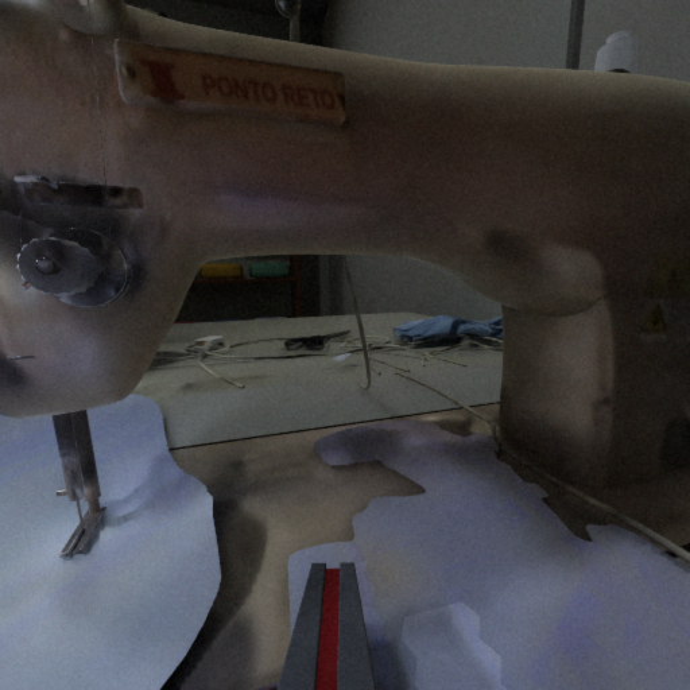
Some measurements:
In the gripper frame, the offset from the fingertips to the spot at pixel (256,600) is 1.2 inches to the left, 0.8 inches down and 1.1 inches forward.
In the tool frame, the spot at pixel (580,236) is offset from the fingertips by 4.6 inches to the right, 5.3 inches up and 2.2 inches forward.
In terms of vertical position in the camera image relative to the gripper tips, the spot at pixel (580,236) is further up.
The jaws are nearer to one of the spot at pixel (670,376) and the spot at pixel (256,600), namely the spot at pixel (256,600).
